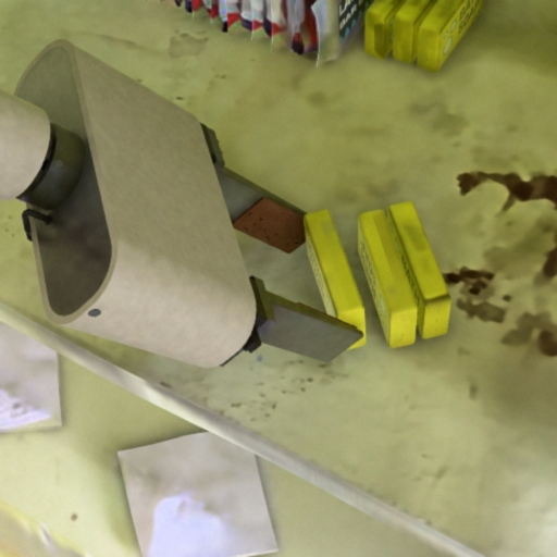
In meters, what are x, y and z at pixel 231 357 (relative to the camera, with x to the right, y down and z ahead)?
(-0.022, 0.036, 0.508)

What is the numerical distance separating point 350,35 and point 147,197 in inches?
12.18

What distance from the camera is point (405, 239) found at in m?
0.60

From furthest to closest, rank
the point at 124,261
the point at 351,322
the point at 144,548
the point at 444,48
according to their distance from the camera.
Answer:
the point at 144,548, the point at 444,48, the point at 351,322, the point at 124,261

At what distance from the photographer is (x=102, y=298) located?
429mm

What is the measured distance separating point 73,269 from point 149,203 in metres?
0.04

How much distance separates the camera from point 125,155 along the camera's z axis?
1.563 ft

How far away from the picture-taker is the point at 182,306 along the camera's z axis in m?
0.45

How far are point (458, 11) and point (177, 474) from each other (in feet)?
1.79

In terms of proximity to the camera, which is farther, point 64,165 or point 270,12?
point 270,12

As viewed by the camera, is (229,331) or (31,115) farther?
(229,331)

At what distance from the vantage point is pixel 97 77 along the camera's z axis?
0.50 meters

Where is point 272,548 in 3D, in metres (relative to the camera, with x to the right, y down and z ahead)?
(-0.005, 0.248, 1.008)

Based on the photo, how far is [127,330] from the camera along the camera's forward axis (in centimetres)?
44.9

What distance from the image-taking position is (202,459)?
1.05 meters

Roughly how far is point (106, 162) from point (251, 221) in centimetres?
14.4

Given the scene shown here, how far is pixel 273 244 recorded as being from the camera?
2.005ft
